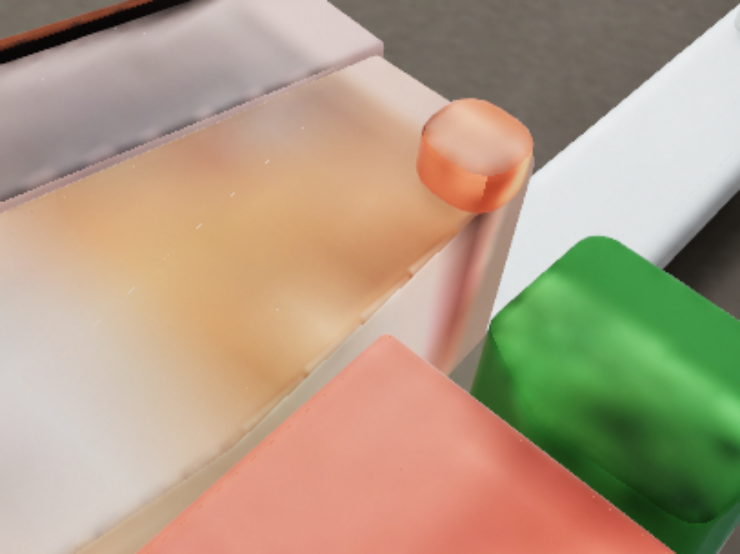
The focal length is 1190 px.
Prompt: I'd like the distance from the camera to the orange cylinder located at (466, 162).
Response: Roughly 25.0 cm from the viewpoint.

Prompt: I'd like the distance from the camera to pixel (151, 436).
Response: Roughly 21.7 cm from the viewpoint.

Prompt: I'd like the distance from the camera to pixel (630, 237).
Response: Roughly 51.2 cm from the viewpoint.

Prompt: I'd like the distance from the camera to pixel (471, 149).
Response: Roughly 25.2 cm from the viewpoint.

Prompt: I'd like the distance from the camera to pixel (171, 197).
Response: Roughly 25.4 cm from the viewpoint.

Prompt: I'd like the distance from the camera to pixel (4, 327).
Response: Roughly 22.9 cm from the viewpoint.

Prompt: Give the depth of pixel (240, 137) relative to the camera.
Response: Looks like 26.7 cm.

